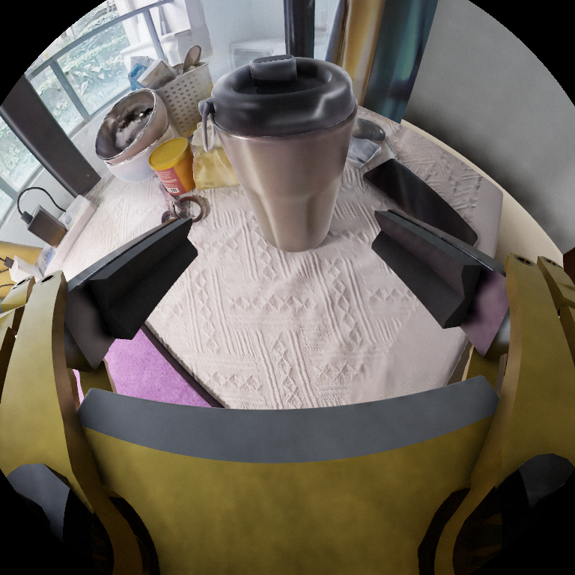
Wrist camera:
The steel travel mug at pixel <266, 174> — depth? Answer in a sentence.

Relative to the camera, the steel travel mug at pixel <266, 174> sits at a depth of 12.5 centimeters.

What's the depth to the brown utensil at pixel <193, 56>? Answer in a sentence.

The camera is separated from the brown utensil at pixel <193, 56> by 21.9 centimeters.

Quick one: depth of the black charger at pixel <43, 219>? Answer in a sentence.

Looking through the camera, the black charger at pixel <43, 219> is about 20.2 centimeters away.

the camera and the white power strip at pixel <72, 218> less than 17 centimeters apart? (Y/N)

N

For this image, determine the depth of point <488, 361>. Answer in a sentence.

Point <488, 361> has a depth from the camera of 4.4 centimeters.

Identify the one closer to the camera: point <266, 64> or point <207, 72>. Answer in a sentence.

In this photo, of point <266, 64> and point <207, 72>, the one closer to the camera is point <266, 64>.

